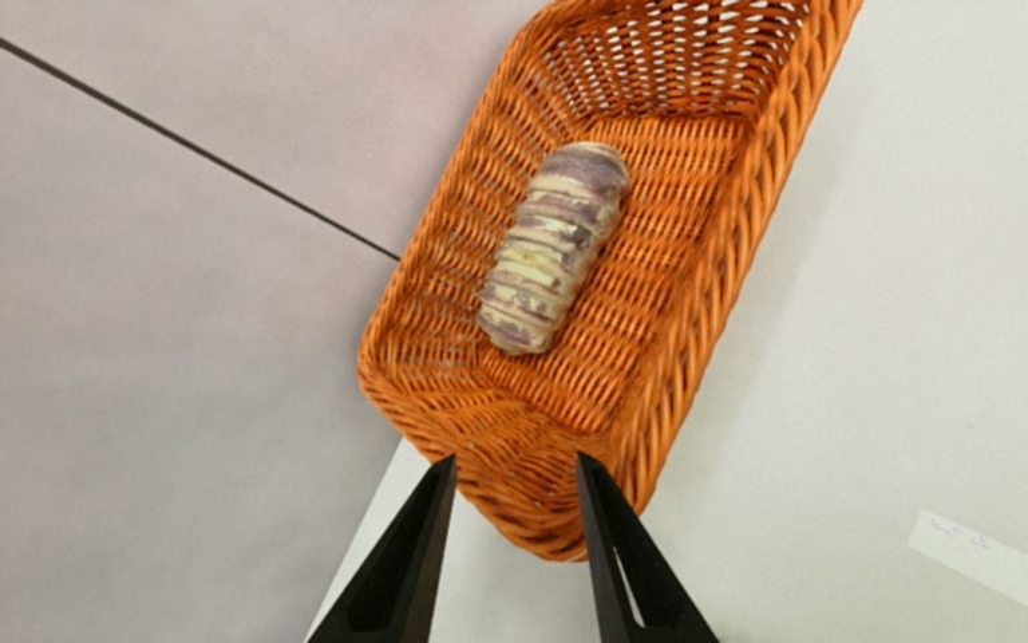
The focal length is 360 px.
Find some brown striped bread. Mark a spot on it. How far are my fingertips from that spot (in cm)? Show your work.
Where the fingertips would meet: pixel (514, 464), depth ≈ 11.3 cm
Brown striped bread: pixel (517, 316), depth ≈ 22.0 cm
Ahead = object depth − fingertip depth = 22.0 − 11.3 = 10.7 cm
Right of the fingertips ≈ 0.2 cm
Down from the fingertips ≈ -4.8 cm
Straight-line distance = √(ahead² + right² + down²) = √(10.7² + 0.2² + (-4.8)²) = 11.7 cm
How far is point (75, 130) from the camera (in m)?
0.151
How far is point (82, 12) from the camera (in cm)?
14.3
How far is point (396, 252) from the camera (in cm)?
27.7
